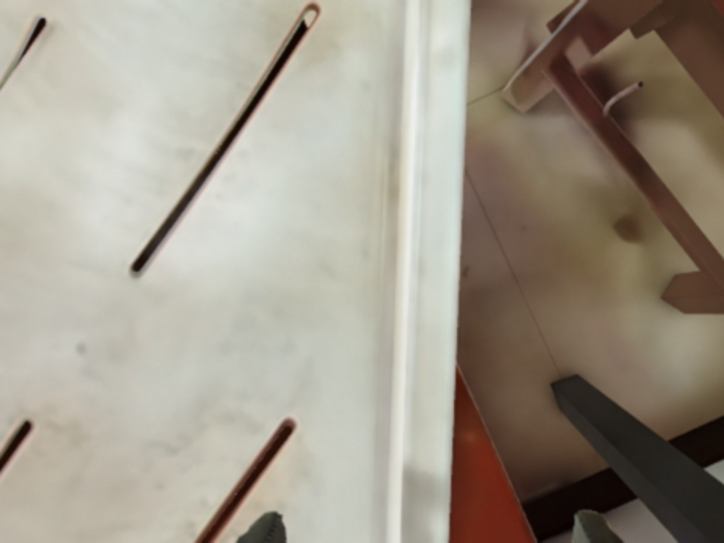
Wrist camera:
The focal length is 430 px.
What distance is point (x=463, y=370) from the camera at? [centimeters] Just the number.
66.5
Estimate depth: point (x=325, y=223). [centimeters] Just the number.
16.8
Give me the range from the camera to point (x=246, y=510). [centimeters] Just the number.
18.3
